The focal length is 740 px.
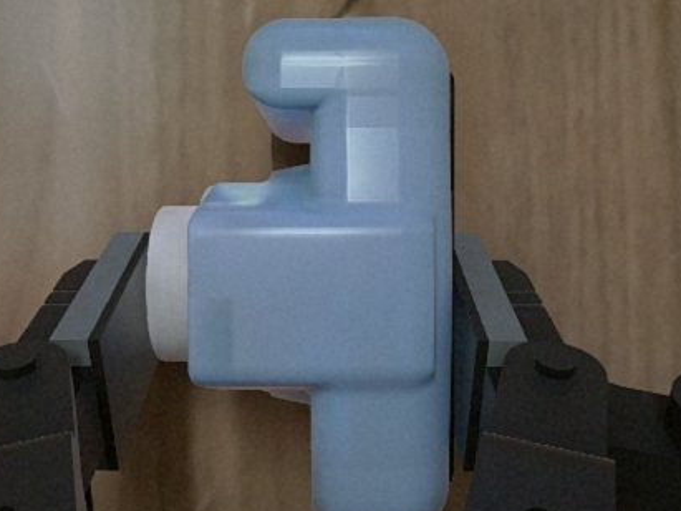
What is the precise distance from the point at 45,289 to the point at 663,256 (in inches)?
5.53

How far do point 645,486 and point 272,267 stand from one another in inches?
2.07

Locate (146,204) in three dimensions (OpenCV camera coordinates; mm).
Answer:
(-41, -11, 155)

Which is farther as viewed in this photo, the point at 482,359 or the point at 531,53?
the point at 531,53

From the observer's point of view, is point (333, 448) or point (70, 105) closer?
point (333, 448)

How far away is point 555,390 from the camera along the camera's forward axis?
0.281ft

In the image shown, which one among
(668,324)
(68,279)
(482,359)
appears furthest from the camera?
(668,324)

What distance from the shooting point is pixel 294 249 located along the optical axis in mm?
100

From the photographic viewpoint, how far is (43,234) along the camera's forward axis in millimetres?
151

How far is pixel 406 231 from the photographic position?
10.0cm

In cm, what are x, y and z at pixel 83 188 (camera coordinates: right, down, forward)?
(-5.4, -1.4, 15.2)

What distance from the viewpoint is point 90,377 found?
9.7cm

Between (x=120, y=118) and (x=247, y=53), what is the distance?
0.058m

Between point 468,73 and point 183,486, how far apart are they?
0.110 m

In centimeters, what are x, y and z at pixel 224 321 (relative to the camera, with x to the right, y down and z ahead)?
(-1.6, 0.9, 10.0)

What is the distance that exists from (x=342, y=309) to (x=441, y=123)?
31mm

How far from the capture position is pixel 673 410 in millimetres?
85

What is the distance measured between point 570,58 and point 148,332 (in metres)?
0.115

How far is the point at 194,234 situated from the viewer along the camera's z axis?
0.100 m

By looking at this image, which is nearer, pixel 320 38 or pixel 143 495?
pixel 320 38

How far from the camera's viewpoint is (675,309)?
17.8 centimetres

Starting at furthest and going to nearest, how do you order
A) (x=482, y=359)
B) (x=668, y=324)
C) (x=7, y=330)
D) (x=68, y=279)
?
(x=668, y=324) > (x=7, y=330) > (x=68, y=279) > (x=482, y=359)

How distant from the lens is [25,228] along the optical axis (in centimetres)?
15.1
